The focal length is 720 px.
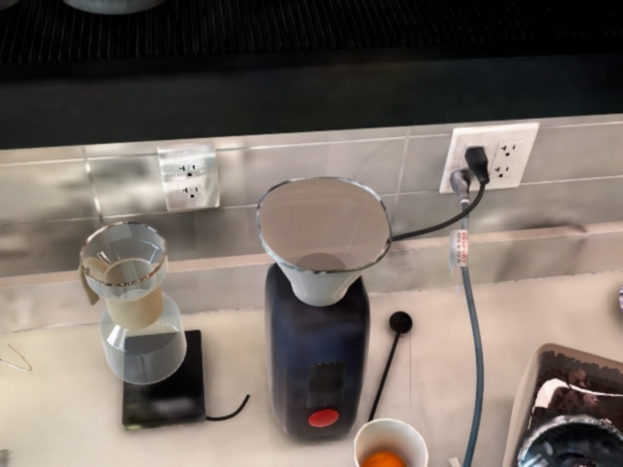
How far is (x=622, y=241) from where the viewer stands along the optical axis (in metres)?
1.14

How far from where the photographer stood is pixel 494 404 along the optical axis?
1023 mm

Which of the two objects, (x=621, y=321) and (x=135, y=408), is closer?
(x=135, y=408)

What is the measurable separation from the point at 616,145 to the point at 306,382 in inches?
21.32

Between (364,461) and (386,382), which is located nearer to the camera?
(364,461)

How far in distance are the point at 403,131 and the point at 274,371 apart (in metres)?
0.34

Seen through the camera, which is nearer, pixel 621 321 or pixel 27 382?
pixel 27 382

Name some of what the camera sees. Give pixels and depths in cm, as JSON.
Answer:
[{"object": "black long spoon", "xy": [399, 326], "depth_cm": 110.5}, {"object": "grinder hopper", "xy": [353, 227], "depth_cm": 77.8}, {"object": "black kitchen scale", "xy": [183, 386], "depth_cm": 99.7}, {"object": "coffee grinder", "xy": [304, 372], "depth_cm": 86.1}, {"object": "glass coffee carafe", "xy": [144, 341], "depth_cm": 93.7}]

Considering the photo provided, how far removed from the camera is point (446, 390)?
1.03 meters

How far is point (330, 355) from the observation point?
0.85 meters

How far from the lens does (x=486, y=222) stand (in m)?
1.08

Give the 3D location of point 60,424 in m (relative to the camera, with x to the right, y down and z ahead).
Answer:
(-0.340, 0.259, 0.980)

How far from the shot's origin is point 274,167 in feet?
3.08

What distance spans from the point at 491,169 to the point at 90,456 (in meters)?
0.66

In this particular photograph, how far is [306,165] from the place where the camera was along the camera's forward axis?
943mm

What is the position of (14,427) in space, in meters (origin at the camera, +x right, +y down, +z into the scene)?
(-0.401, 0.262, 0.975)

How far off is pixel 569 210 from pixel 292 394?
51.9 cm

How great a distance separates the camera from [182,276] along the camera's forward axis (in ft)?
3.42
